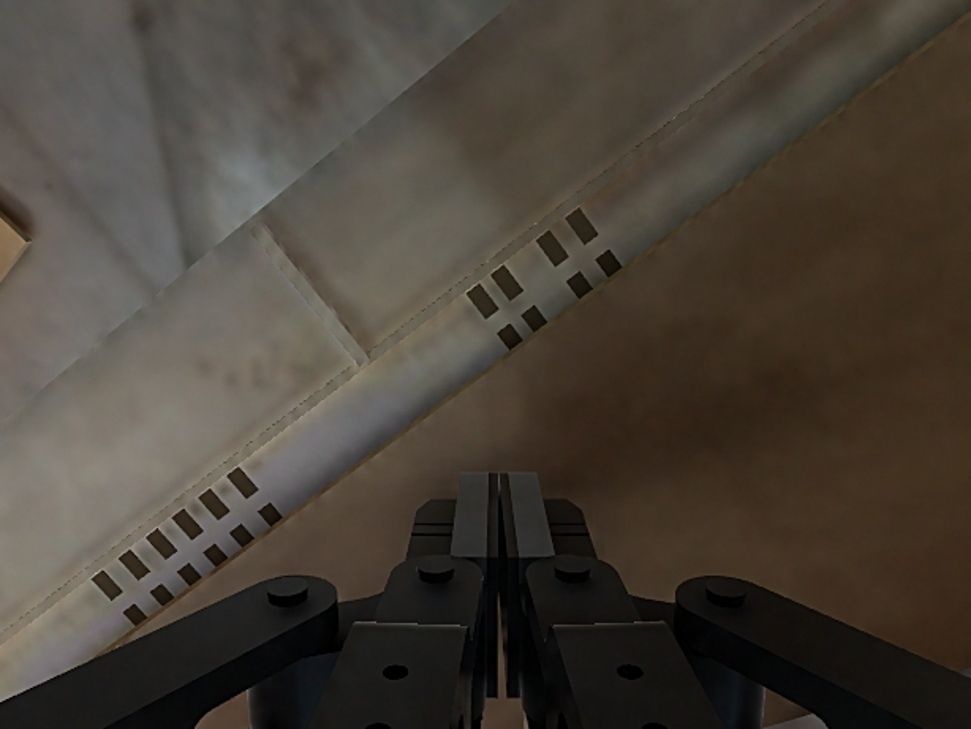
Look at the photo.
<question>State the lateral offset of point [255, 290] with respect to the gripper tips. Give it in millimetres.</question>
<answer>From here, 48 millimetres left.</answer>
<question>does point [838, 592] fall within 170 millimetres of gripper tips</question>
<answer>Yes</answer>
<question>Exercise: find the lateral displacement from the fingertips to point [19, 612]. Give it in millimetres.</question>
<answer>Close to 104 millimetres left.</answer>
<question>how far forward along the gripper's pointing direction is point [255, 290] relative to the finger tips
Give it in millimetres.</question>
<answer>32 millimetres or so.</answer>
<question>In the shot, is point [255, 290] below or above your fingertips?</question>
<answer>In the shot, point [255, 290] is above the fingertips.</answer>
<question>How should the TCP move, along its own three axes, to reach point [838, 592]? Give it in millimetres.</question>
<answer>The gripper should go 70 millimetres right, 21 millimetres down and 22 millimetres forward.</answer>
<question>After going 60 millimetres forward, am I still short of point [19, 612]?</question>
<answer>No</answer>
